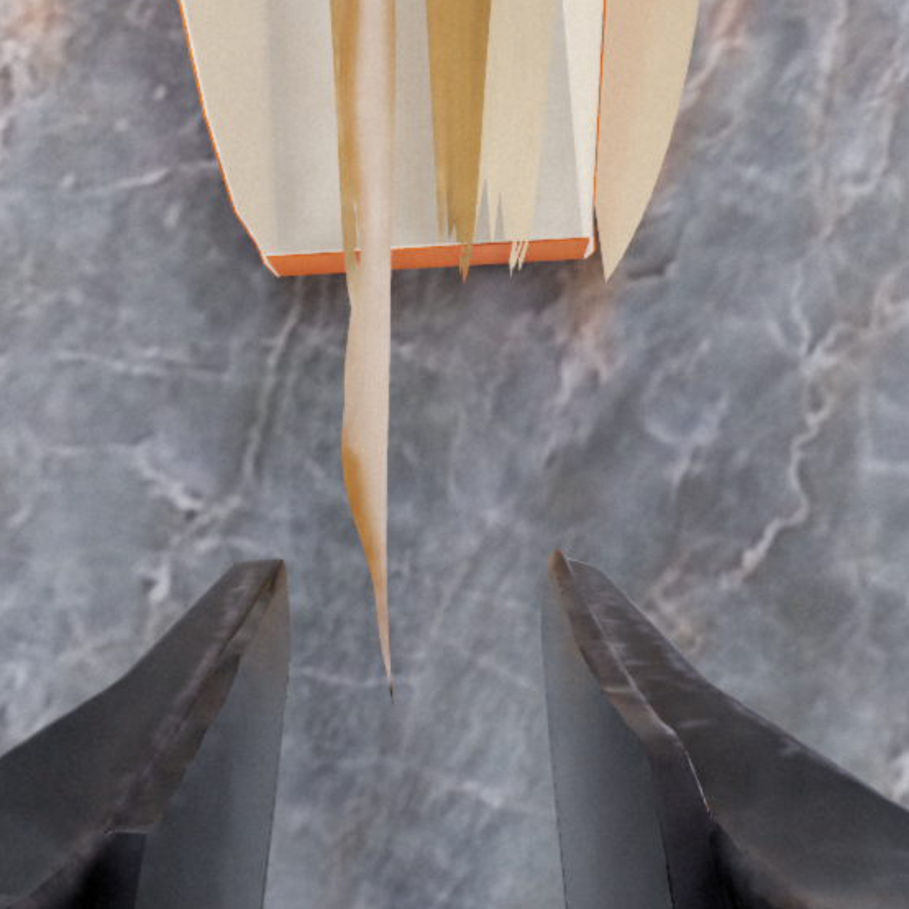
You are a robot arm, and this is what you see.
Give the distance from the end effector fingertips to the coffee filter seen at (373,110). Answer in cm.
That's about 4.3 cm.
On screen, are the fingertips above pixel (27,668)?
Yes.
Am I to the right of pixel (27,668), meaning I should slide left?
yes
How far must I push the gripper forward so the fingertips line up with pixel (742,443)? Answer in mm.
Around 56 mm to go.
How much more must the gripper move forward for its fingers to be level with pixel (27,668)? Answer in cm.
Roughly 2.9 cm ahead of the tips.
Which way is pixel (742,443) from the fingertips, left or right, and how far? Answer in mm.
49 mm to the right or so.
